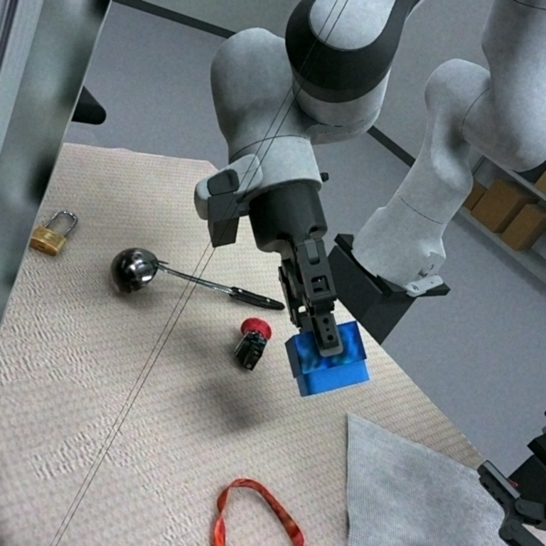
> What is the distance between the camera and the red push button switch at (257, 339)? [inches] Use a full sentence.
The red push button switch at (257, 339) appears at a camera distance of 28.6 in.
> What's the camera's distance to the blue box at (322, 372)? [inches] Use a full sentence.
Along the camera's viewing axis, the blue box at (322, 372) is 21.5 in out.
> How far does the silver ladle at (134, 267) lie from the point of view of this shot? [inches] Use a full sentence.
The silver ladle at (134, 267) appears at a camera distance of 28.2 in.
> Camera-to-brass padlock at (52, 244) range? [inches] Use a full sentence.
The brass padlock at (52, 244) is at a depth of 28.3 in.
> How far does the surface at (542, 483) lie from the point of view of this shot? [inches] Use a full sentence.
The surface at (542, 483) sits 34.5 in from the camera.
